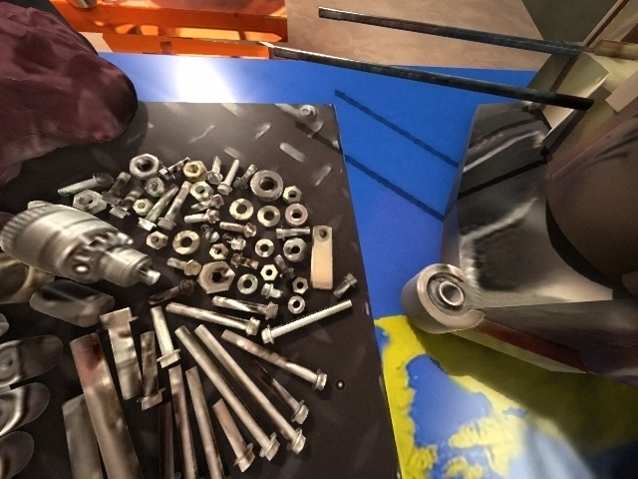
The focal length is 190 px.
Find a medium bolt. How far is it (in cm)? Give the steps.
Location: (158, 318)
Edge pixels: (163, 312), (169, 364)
Span in pixels = sqrt((169 - 163)^2 + (364 - 312)^2) = 52 px
Physical span: about 3.0 cm
Depth = focal length * physical span / span in pixels = 190 * 3.0 / 52 = 11.0 cm
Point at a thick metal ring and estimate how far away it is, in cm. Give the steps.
Location: (259, 194)
Edge pixels: (250, 185), (282, 185)
Span in pixels = 282 - 250 = 32 px
Physical span: about 2.4 cm
Depth = focal length * physical span / span in pixels = 190 * 2.4 / 32 = 14.2 cm
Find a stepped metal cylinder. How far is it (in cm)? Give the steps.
Location: (103, 255)
Edge pixels: (71, 279), (92, 215)
Span in pixels = sqrt((92 - 71)^2 + (279 - 215)^2) = 67 px
Physical span: about 3.7 cm
Depth = focal length * physical span / span in pixels = 190 * 3.7 / 67 = 10.5 cm
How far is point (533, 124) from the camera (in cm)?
14.4
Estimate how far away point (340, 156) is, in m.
0.17
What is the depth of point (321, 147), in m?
0.17
